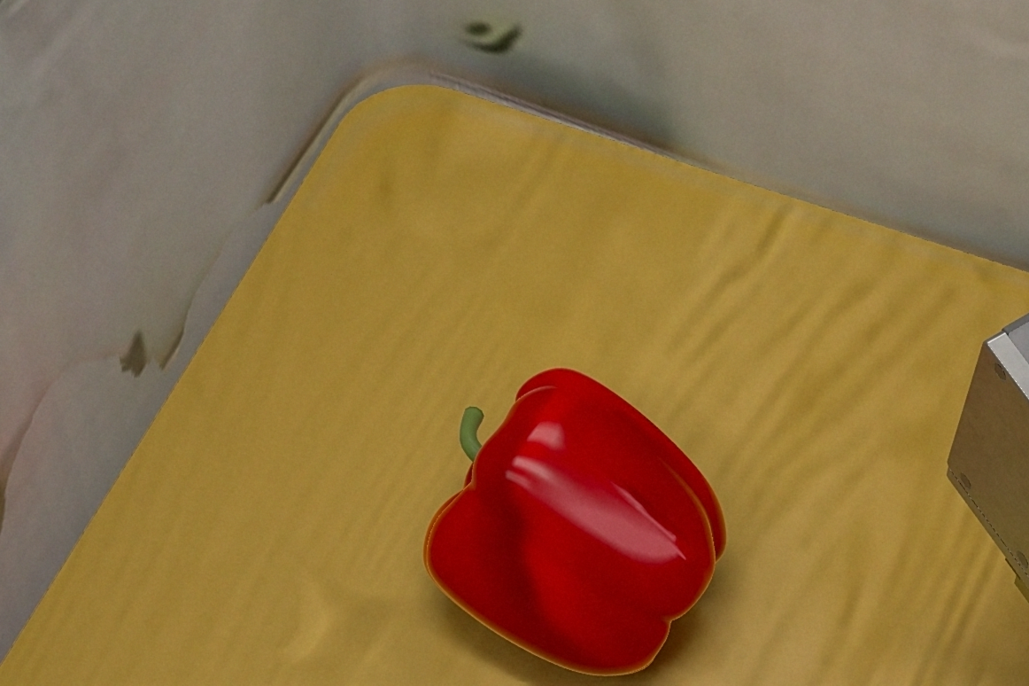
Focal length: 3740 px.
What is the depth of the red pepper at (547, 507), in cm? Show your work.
True size: about 8.6 cm
Endpoints: (459, 441), (687, 612)
Size in the image = sqrt((687 - 459)^2 + (612 - 441)^2) = 285 px
Distance = focal length * true size / size in the image = 3740 * 8.6 / 285 = 112.9 cm
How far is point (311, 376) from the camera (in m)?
1.20
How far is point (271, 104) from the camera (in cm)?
122.9
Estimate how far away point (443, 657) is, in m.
1.14
